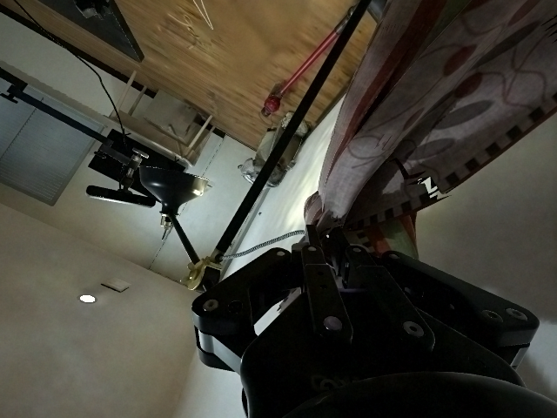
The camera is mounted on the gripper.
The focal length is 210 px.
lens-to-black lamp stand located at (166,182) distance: 60.0 centimetres.
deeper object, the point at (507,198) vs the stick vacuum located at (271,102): The stick vacuum located at (271,102).
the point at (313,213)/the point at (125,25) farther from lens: The point at (125,25).
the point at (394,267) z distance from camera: 11.3 centimetres.
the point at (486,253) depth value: 20.8 centimetres.
